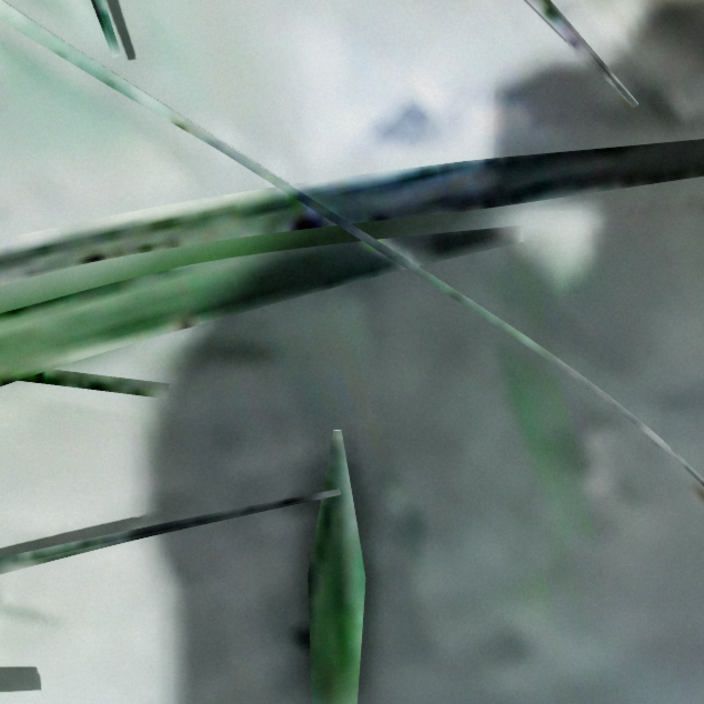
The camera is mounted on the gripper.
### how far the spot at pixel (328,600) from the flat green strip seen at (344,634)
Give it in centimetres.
About 1.1 centimetres.

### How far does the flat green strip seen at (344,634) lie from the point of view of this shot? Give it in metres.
About 0.134 metres.

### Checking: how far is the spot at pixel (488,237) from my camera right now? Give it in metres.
About 0.125 metres.

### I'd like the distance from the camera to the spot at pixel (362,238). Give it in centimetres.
About 12.3 centimetres.

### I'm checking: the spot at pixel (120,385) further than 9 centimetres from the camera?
Yes.

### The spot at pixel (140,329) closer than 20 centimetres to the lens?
Yes.

